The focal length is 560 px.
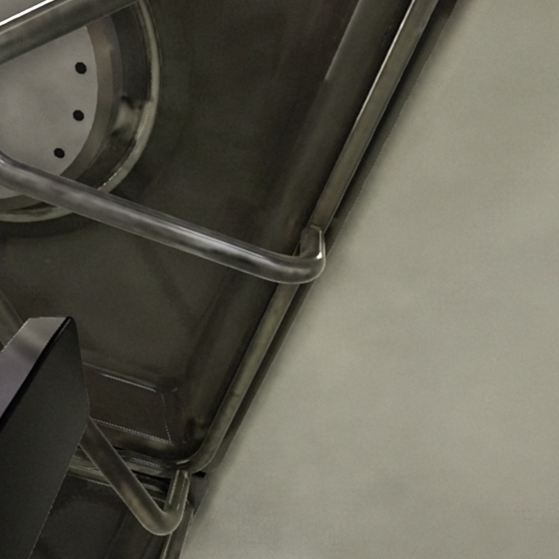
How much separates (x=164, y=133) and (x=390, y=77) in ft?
0.229

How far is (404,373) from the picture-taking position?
0.192 meters

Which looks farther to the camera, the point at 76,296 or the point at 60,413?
the point at 76,296

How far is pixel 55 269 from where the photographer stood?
0.630ft

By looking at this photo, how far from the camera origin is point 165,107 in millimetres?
165

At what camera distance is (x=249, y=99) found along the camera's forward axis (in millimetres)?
168

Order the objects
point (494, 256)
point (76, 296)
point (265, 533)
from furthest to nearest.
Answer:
point (265, 533) → point (76, 296) → point (494, 256)

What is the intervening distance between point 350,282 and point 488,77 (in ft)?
0.226

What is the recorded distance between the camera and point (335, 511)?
0.729 ft

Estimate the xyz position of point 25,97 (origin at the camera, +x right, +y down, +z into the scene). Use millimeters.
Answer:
(-66, -47, 143)

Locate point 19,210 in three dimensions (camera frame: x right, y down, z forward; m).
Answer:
(-0.084, -0.022, 0.177)

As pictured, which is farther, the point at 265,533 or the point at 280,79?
the point at 265,533

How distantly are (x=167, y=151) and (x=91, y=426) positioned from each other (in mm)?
85

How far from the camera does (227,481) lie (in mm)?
213

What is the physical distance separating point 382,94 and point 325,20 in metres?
0.034

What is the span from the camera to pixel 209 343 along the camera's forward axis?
20.4cm

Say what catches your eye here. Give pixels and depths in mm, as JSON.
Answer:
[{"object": "grate", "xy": [60, 19], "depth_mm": 105}]

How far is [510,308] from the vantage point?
0.181 m
